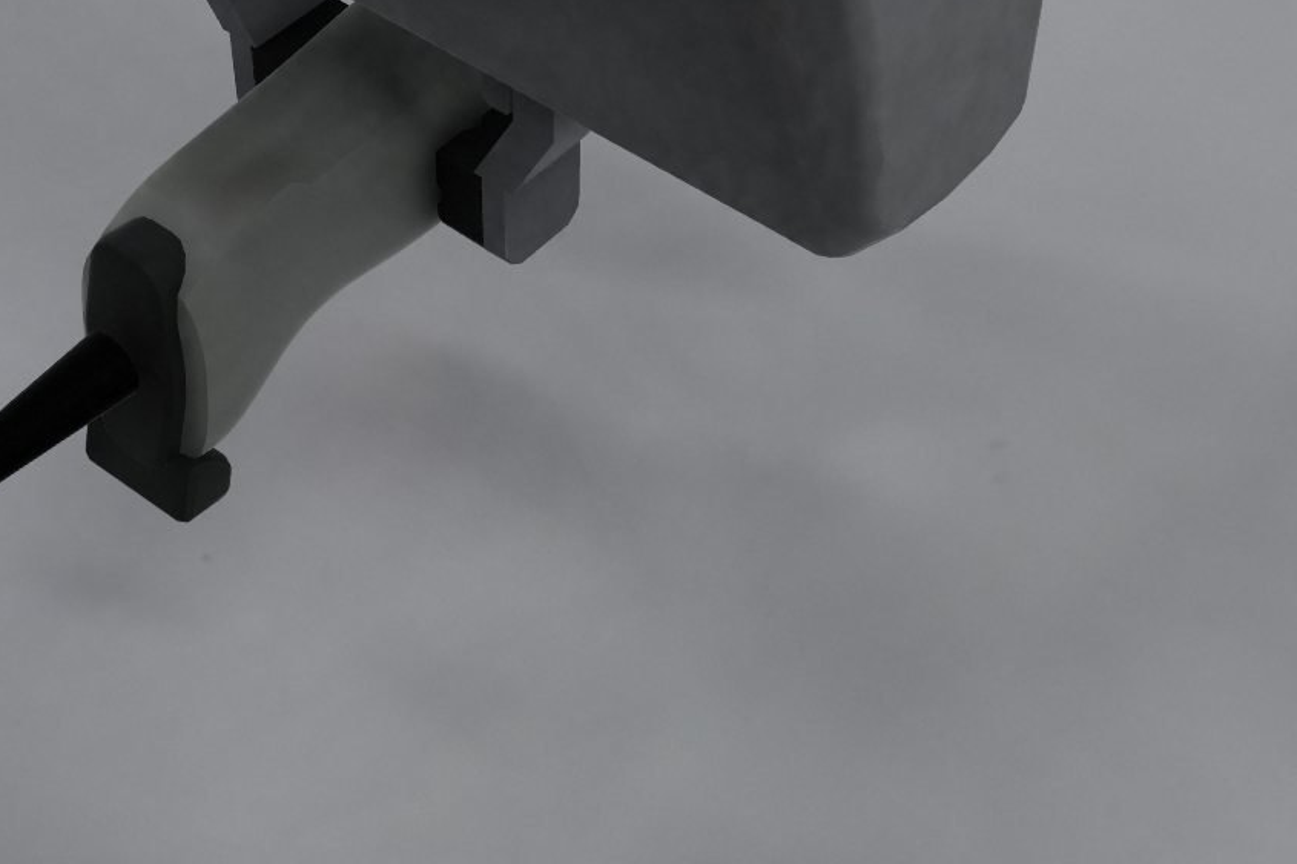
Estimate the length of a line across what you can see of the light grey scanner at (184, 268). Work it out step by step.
Actual size ≈ 3.3 cm
Opposite edges: (115, 214), (286, 349)
Apparent size = √((286 - 115)² + (349 - 214)²) = 218 px
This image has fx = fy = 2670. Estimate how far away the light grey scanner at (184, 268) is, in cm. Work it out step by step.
Distance from the camera = focal length · actual size / apparent size = 2670 · 3.3 / 218 = 40.4 cm
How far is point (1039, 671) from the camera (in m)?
0.474
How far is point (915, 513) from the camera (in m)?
0.502
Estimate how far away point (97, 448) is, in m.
0.417
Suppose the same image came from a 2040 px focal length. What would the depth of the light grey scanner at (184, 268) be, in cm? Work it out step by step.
Distance from the camera = focal length · actual size / apparent size = 2040 · 3.3 / 218 = 30.9 cm
